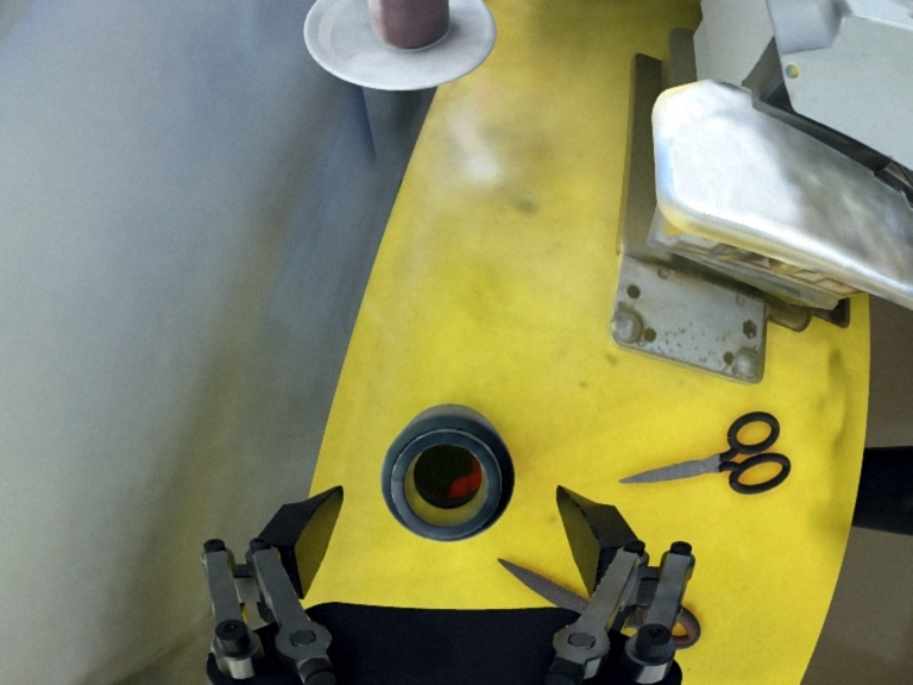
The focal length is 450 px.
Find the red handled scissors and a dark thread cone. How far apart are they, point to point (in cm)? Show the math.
Red handled scissors: pixel (552, 595), depth ≈ 28.3 cm
Dark thread cone: pixel (454, 420), depth ≈ 15.4 cm
Offset across the image ≈ 17.0 cm
Depth offset = 28.3 − 15.4 = 12.9 cm
Straight-line distance = √(offset across the image² + depth offset²) = √(17.0² + 12.9²) = 21.3 cm
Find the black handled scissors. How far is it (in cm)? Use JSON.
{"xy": [696, 470], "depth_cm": 30.1}
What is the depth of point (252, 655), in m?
0.061
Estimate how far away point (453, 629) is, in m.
0.081
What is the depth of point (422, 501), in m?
0.165
